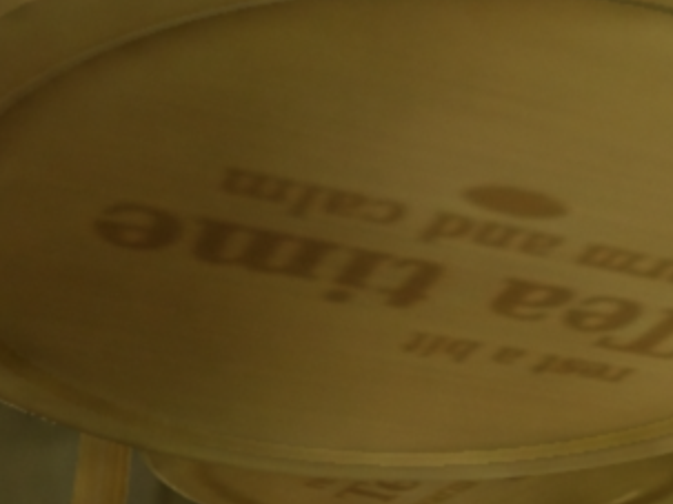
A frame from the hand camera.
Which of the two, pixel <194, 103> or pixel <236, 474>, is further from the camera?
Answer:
Pixel <236, 474>.
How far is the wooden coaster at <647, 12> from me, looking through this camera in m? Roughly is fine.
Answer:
0.06 m.
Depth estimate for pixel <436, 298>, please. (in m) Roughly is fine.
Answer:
0.09 m.
